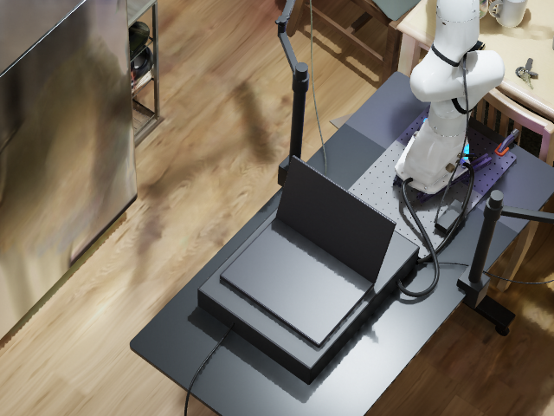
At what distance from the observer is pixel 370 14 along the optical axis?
5.112m

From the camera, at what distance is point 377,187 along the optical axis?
420.1cm

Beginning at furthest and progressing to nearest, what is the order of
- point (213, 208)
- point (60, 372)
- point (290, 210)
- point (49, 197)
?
1. point (213, 208)
2. point (60, 372)
3. point (49, 197)
4. point (290, 210)

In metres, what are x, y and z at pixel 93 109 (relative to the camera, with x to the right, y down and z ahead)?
(-0.531, -0.285, 4.353)

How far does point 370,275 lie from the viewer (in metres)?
3.900

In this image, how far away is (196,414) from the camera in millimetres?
4663

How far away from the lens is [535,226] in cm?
471.7

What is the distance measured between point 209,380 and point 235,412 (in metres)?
0.111

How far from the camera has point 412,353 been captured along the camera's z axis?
392.3 cm

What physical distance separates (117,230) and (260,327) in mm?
1305

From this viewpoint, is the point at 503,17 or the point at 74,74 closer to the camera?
the point at 74,74

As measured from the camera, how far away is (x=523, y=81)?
445.6cm

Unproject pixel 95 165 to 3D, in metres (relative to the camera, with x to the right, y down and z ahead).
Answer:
(-0.551, -0.128, 4.565)

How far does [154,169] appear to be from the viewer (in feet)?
17.000

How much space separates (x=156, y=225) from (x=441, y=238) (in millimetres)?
1270

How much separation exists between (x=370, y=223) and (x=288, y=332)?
1.149ft

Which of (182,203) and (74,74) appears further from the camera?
(182,203)
